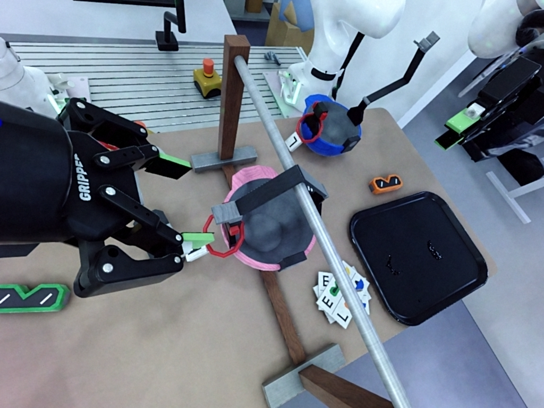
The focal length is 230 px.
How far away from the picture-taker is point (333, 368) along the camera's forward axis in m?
0.405

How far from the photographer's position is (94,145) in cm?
16.6

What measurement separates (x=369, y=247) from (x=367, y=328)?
0.374 meters

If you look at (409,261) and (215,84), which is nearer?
(409,261)

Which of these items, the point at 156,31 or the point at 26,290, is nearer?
the point at 26,290

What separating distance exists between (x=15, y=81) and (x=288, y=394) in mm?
790

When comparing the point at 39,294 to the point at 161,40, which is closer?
the point at 39,294

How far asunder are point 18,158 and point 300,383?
1.487 ft

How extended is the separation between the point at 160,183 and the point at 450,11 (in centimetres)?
167.1

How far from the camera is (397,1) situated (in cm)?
54.6

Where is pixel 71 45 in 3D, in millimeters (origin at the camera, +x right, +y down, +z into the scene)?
(-645, -510, 745)

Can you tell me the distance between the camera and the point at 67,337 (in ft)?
1.164

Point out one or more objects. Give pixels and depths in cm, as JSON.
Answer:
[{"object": "green goggles", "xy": [16, 300], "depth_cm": 34.1}, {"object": "rack", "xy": [349, 395], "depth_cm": 26.5}, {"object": "emergency stop button", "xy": [205, 75], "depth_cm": 74.6}, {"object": "black tray", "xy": [408, 279], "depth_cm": 53.9}, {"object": "blue round container", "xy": [343, 131], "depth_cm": 65.1}]

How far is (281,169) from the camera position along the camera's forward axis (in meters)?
0.588

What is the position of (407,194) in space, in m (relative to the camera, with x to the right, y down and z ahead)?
(0.385, -0.026, 0.657)

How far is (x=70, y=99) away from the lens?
0.167 m

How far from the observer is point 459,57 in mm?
1217

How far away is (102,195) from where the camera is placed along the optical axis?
146 mm
